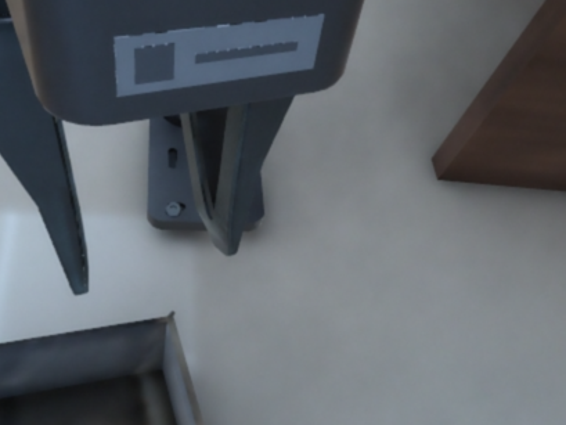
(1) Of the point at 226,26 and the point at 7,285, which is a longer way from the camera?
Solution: point at 7,285
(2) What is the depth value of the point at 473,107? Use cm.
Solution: 36.2
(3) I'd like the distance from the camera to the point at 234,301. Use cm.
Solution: 32.5
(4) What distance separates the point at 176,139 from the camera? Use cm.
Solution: 35.3
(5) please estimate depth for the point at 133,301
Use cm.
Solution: 31.2
